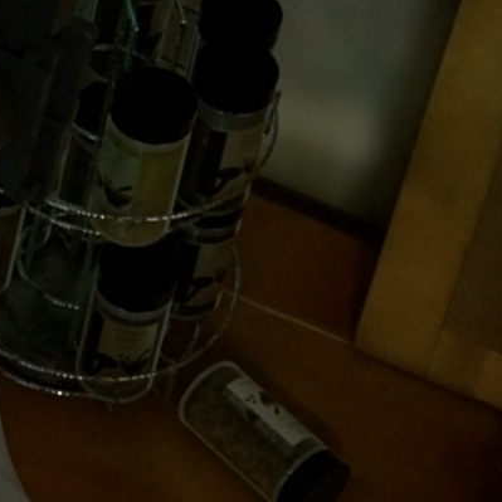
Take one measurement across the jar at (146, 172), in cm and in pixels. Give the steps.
True span ≈ 4.3 cm
Opposite edges: (98, 161), (179, 181)
Span in the image = sqrt((179 - 98)^2 + (181 - 161)^2) = 83 px
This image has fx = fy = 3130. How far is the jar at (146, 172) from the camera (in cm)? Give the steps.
Distance from the camera = focal length * true span / span in the image = 3130 * 4.3 / 83 = 162.2 cm
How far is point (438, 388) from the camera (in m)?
1.775
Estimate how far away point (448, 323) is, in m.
1.742
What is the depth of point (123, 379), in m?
1.689
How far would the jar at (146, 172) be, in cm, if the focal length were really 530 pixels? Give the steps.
Distance from the camera = focal length * true span / span in the image = 530 * 4.3 / 83 = 27.5 cm
